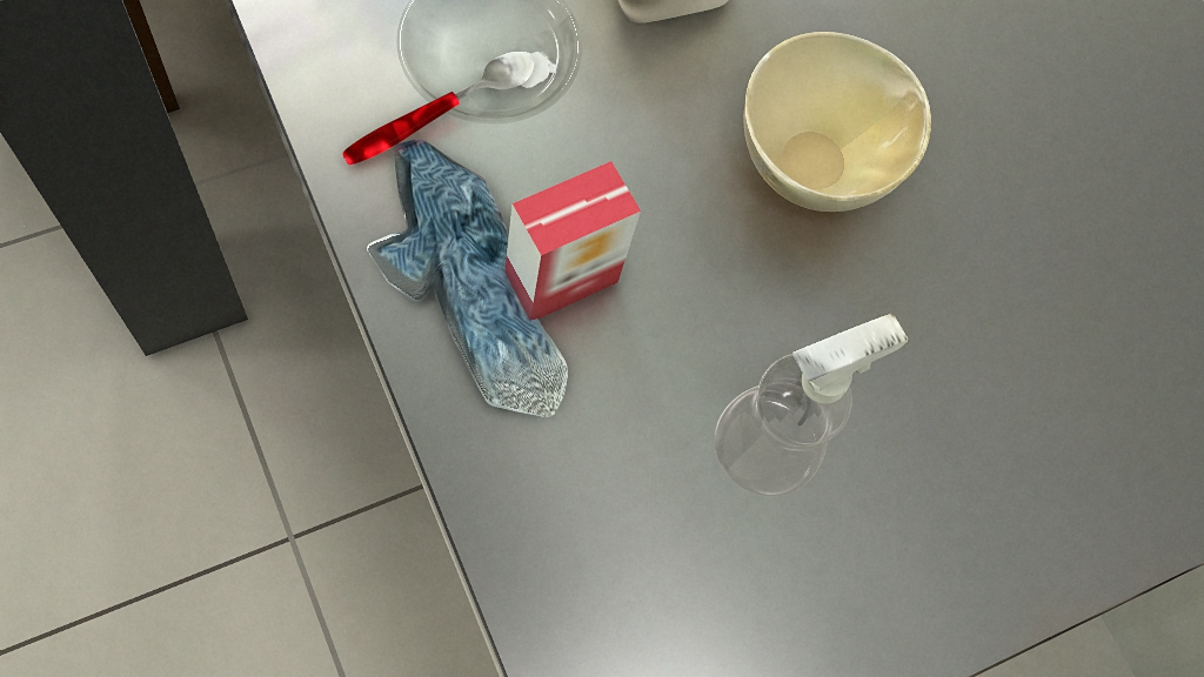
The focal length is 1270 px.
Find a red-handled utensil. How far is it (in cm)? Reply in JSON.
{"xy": [363, 149], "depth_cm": 96.9}
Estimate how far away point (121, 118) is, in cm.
119.4
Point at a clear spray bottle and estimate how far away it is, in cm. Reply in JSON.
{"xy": [771, 450], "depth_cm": 86.4}
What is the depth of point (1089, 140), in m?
1.060
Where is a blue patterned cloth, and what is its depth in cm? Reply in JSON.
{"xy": [486, 333], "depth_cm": 91.9}
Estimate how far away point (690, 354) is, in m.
0.951
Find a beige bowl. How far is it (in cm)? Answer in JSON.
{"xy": [843, 143], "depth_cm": 102.4}
